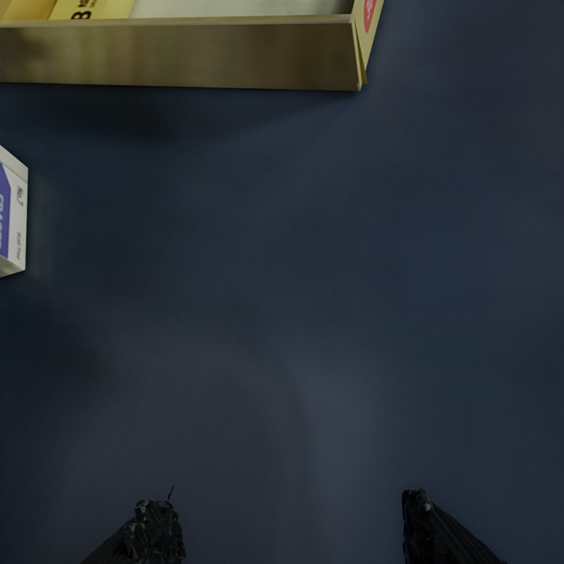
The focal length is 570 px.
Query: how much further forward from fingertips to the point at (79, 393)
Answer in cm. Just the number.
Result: 6.9
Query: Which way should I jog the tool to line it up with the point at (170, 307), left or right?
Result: left
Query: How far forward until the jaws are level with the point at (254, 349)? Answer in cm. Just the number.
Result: 6.5
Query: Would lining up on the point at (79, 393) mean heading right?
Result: no
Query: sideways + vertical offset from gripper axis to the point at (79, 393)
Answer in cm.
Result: left 6.0 and down 1.6
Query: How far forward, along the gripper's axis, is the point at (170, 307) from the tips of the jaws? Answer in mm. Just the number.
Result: 80
